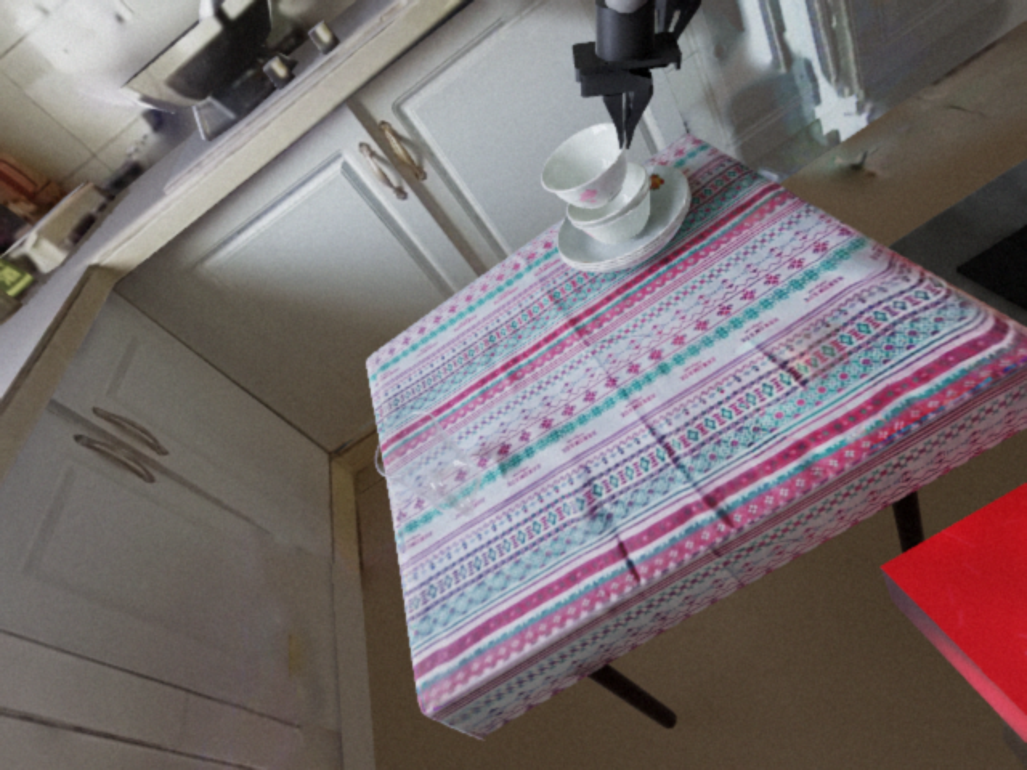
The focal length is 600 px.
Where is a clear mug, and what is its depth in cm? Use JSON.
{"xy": [437, 482], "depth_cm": 58.2}
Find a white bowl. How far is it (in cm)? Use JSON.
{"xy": [583, 159], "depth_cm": 72.8}
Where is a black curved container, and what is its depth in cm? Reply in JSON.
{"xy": [207, 68], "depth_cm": 110.4}
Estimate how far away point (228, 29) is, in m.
1.09
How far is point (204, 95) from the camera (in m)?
1.16
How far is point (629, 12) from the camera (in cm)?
54.7
